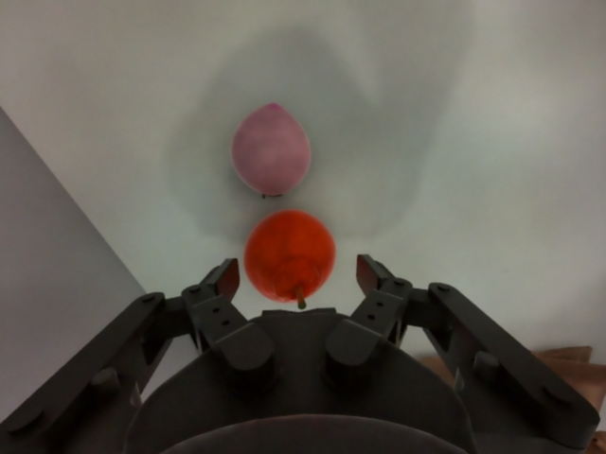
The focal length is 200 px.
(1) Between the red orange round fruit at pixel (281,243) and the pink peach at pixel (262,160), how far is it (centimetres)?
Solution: ~6.1 centimetres
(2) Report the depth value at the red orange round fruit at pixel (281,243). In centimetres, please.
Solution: ~15.0 centimetres
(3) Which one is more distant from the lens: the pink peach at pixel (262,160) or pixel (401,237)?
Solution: pixel (401,237)
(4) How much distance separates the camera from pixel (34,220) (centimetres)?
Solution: ~16.5 centimetres
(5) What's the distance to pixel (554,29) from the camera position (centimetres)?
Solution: ~17.7 centimetres
